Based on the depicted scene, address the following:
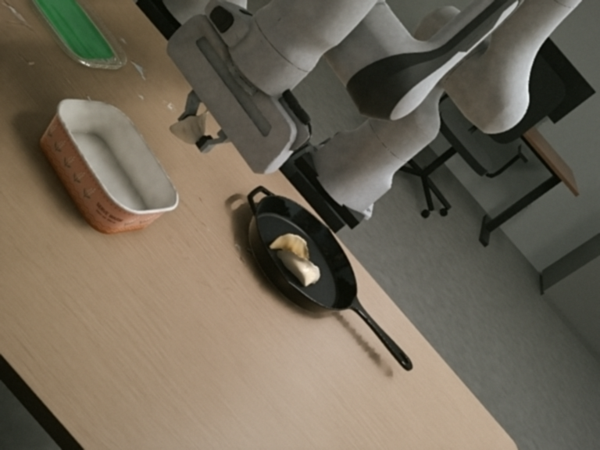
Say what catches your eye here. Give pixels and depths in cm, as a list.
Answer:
- dumpling [185,130]: 78.3 cm
- clear lid [87,33]: 98.1 cm
- black frying pan [280,214]: 105.9 cm
- food container [112,169]: 81.2 cm

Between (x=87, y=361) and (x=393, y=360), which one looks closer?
(x=87, y=361)

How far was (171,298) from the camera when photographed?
75.4 cm

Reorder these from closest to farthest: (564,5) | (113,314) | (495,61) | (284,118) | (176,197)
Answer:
(113,314) < (284,118) < (176,197) < (564,5) < (495,61)

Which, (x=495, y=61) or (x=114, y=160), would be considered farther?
(x=495, y=61)

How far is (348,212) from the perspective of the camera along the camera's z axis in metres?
1.249

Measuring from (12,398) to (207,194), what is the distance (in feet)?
2.451

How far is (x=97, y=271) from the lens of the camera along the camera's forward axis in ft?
2.281

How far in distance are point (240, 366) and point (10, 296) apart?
27.9 cm

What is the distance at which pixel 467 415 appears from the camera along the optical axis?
112.0 centimetres

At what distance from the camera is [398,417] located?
952 mm

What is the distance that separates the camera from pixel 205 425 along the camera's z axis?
26.41 inches

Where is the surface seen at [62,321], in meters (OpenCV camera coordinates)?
(-0.227, 0.092, 0.622)

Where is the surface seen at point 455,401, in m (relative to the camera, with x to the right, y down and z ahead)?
(0.267, 0.304, 1.119)

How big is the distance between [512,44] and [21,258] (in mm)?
807

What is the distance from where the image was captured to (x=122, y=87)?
966 millimetres

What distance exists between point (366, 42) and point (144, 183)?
0.321m

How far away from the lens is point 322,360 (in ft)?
2.956
